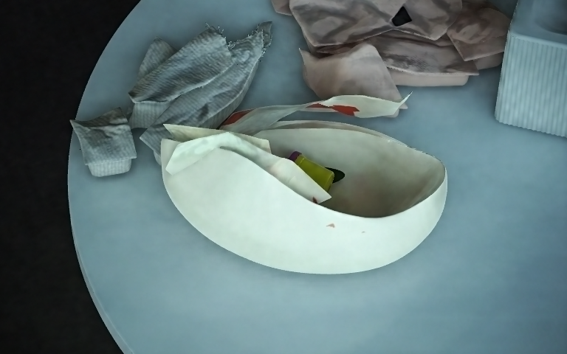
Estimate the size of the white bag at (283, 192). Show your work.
Real span ~ 32.2 cm
Endpoints: (177, 208), (445, 169)
Apparent span = sqrt((445 - 177)**2 + (208 - 169)**2) = 271 px
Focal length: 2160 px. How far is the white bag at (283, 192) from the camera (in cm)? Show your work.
Distance from the camera = focal length * real span / apparent span = 2160 * 32.2 / 271 = 256.6 cm
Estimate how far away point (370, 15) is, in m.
2.805
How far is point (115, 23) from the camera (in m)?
3.870
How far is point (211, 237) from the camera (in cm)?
256.6
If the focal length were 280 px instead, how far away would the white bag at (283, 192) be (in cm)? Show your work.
Distance from the camera = focal length * real span / apparent span = 280 * 32.2 / 271 = 33.3 cm
